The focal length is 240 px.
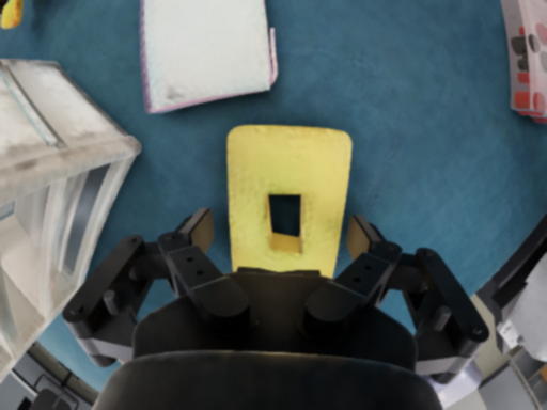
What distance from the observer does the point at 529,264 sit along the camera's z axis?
175mm

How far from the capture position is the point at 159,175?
0.534 feet

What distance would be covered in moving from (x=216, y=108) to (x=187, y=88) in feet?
0.09

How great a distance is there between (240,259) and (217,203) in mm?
44

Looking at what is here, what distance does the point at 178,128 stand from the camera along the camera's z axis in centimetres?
15.0

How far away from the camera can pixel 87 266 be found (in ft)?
0.64

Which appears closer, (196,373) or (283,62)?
(196,373)

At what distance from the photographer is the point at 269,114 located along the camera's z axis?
0.477ft

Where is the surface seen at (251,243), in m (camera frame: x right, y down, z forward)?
(-0.014, 0.025, 0.150)

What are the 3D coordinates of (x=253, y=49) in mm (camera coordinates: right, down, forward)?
(-11, -85, 111)

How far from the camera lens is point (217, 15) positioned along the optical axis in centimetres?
10.4

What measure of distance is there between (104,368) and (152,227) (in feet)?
1.27

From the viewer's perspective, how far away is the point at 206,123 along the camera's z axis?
0.488ft

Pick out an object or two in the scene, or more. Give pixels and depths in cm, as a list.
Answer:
- yellow sponge block (274, 168): 13.3 cm

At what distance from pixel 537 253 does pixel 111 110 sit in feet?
1.61

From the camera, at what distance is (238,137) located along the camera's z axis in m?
0.13

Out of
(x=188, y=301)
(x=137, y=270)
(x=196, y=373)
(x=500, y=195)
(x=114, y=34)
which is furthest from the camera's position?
(x=500, y=195)

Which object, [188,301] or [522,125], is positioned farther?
[522,125]
